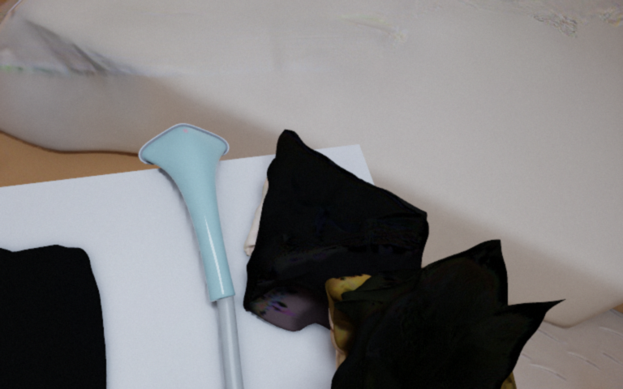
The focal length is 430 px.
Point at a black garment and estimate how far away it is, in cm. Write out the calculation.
Pixel: (470, 330)
Edge pixels: (345, 314), (545, 314)
Size in the image = 545 - 345 = 200 px
True size ≈ 22.7 cm
Depth = focal length × true size / size in the image = 430 × 22.7 / 200 = 48.8 cm
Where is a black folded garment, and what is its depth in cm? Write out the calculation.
Pixel: (315, 224)
Edge pixels: (259, 223), (421, 262)
Size in the image = √((421 - 259)² + (262 - 223)²) = 167 px
True size ≈ 24.3 cm
Depth = focal length × true size / size in the image = 430 × 24.3 / 167 = 62.6 cm
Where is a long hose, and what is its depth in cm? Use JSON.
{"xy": [234, 365], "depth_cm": 56.6}
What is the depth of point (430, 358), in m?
0.465
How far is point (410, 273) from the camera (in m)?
0.560
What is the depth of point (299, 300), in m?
0.647
